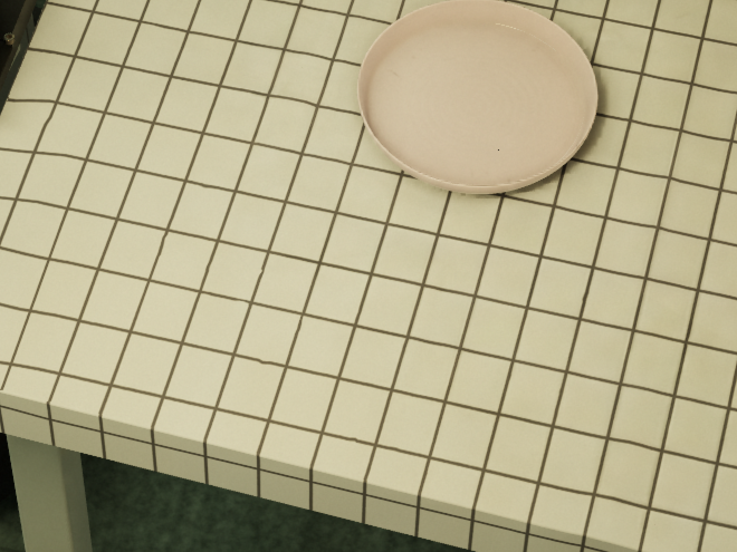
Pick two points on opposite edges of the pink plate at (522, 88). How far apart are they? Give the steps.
Real size: about 18.5 cm
Edges: (357, 95), (598, 95)
Apparent size = 598 - 357 = 241 px
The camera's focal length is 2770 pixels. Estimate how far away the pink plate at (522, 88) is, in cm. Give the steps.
Distance from the camera = focal length * real size / apparent size = 2770 * 18.5 / 241 = 212.6 cm
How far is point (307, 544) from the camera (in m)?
2.774
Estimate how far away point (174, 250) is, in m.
2.070
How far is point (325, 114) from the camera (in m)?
2.140
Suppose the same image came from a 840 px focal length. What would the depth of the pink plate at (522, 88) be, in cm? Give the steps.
Distance from the camera = focal length * real size / apparent size = 840 * 18.5 / 241 = 64.5 cm
